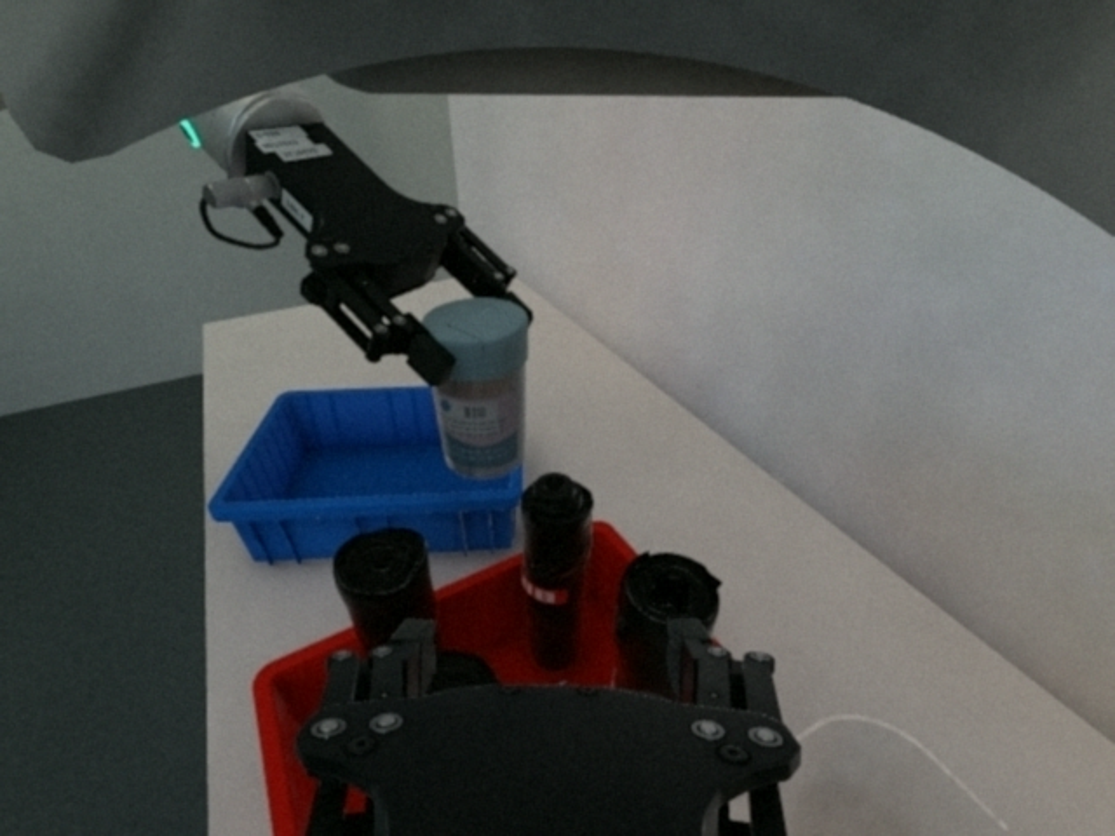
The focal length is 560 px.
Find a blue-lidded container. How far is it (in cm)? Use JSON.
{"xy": [493, 408], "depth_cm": 26.2}
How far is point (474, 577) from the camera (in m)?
0.373
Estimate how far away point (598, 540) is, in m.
0.413
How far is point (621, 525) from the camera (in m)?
0.512
